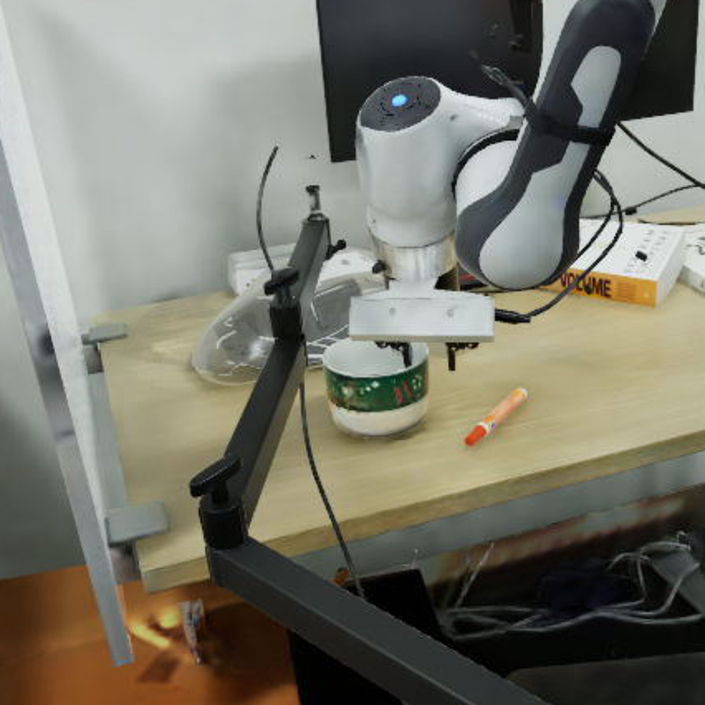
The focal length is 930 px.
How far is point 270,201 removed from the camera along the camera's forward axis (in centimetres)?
160.5

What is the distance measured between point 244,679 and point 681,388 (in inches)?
24.10

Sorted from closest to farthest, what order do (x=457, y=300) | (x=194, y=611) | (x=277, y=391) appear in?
(x=277, y=391) < (x=457, y=300) < (x=194, y=611)

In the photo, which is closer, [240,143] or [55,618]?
[55,618]

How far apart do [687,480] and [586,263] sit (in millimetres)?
972

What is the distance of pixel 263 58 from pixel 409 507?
88.6 cm

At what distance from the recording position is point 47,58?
1.423 metres

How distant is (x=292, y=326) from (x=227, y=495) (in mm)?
206

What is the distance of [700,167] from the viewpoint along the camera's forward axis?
1.841m

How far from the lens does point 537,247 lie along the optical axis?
28.55 inches

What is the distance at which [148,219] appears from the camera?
5.098 feet

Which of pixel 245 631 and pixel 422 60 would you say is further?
pixel 422 60

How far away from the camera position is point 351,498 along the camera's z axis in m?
0.939

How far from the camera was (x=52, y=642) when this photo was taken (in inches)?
45.44

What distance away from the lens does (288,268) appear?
67.7 centimetres

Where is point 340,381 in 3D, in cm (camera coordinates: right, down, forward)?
(-1.3, 3.1, 101.2)

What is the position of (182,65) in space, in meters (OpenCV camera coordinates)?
(-0.267, -0.453, 1.483)
